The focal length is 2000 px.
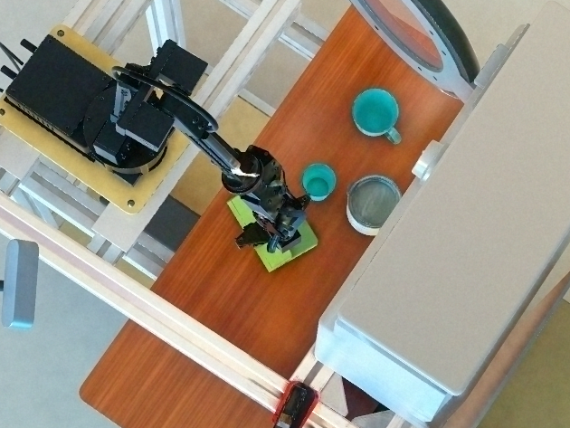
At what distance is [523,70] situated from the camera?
1963 mm

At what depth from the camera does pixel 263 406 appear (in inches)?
93.95

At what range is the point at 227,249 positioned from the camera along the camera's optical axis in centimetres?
242.1

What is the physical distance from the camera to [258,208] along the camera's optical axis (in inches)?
87.04

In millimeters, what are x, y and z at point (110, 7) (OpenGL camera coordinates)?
(-212, 252, -2436)

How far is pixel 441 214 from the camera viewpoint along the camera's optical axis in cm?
193.7

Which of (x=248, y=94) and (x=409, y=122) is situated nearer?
(x=409, y=122)

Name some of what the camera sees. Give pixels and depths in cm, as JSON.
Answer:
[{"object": "teal cup", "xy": [323, 185], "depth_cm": 243.3}, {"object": "washing machine", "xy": [521, 148], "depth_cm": 194.9}, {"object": "turquoise mug", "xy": [377, 118], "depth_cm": 245.0}]

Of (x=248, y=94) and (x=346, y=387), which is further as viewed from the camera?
(x=248, y=94)

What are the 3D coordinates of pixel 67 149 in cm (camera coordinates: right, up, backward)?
(-26.0, 7.7, -238.9)

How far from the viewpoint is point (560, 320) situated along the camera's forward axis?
2560 millimetres

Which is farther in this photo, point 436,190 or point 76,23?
point 76,23

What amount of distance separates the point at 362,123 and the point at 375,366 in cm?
48.7

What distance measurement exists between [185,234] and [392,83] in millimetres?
637

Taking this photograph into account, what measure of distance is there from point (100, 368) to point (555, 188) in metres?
0.69

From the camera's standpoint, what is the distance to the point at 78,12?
8.180 feet

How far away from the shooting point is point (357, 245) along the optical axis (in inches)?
95.41

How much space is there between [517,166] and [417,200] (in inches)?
4.06
